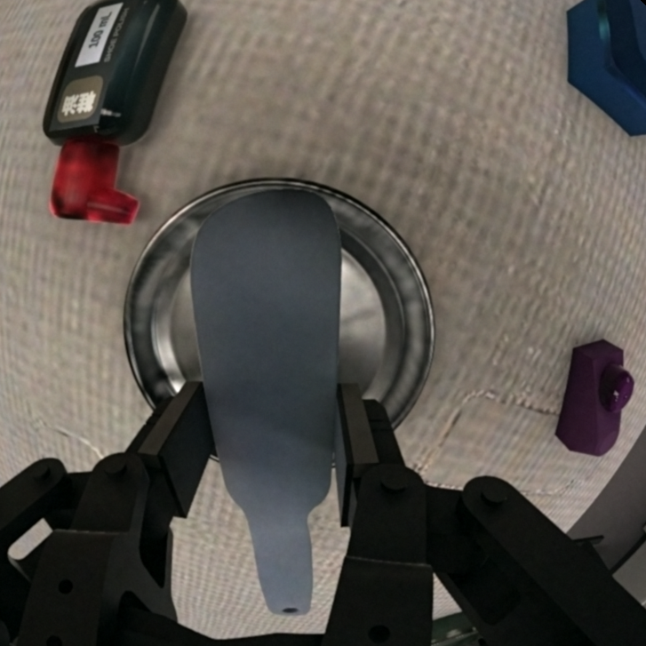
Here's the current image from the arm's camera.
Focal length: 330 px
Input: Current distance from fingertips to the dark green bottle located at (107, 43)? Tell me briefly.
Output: About 160 millimetres.
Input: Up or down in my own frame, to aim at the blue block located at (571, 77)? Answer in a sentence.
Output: Head up to aim at the blue block located at (571, 77).
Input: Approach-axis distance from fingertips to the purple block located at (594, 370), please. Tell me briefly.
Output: 39 millimetres in the pointing direction.
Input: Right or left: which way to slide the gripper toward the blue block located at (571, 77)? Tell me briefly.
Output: Going by the photo, right.
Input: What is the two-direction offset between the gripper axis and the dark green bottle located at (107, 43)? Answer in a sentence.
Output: To line the gripper up with the dark green bottle located at (107, 43) in its own frame, it should move 70 millimetres to the left and 140 millimetres up.
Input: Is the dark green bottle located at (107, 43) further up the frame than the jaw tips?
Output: Yes.
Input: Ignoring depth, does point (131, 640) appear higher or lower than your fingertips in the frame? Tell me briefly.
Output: In the frame, point (131, 640) appears lower than the fingertips.
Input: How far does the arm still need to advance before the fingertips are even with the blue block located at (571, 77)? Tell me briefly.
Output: 61 millimetres more.
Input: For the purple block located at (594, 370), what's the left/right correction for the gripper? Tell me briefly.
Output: Roughly 171 millimetres to the right.
